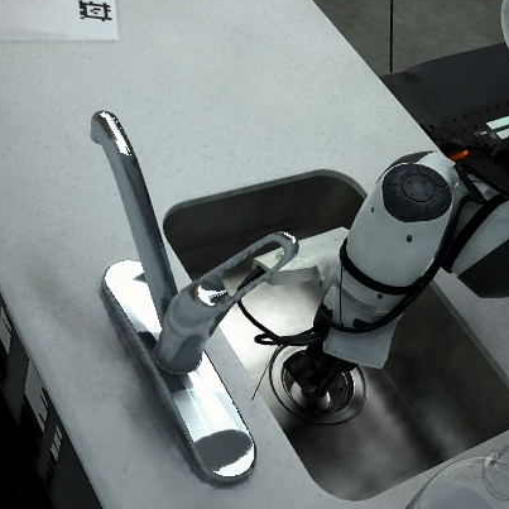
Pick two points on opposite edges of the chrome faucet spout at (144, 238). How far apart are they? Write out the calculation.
True size: about 25.6 cm
Edges: (102, 110), (189, 371)
Size in the image = sqrt((189 - 102)^2 + (371 - 110)^2) = 275 px
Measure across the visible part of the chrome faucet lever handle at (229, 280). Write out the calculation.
True size: about 13.9 cm
Edges: (167, 339), (282, 231)
Size in the image = sqrt((282 - 167)^2 + (339 - 231)^2) = 158 px
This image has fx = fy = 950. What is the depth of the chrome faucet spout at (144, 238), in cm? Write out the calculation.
Depth = focal length * true size / size in the image = 950 * 25.6 / 275 = 88.4 cm
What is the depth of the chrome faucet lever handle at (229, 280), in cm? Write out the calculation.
Depth = focal length * true size / size in the image = 950 * 13.9 / 158 = 83.6 cm
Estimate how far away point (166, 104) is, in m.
1.145
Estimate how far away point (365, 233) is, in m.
0.907
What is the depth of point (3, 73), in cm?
109.7
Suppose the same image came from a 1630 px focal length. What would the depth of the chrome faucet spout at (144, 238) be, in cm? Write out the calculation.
Depth = focal length * true size / size in the image = 1630 * 25.6 / 275 = 151.7 cm
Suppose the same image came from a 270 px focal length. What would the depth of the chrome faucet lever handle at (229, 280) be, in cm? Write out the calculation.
Depth = focal length * true size / size in the image = 270 * 13.9 / 158 = 23.8 cm
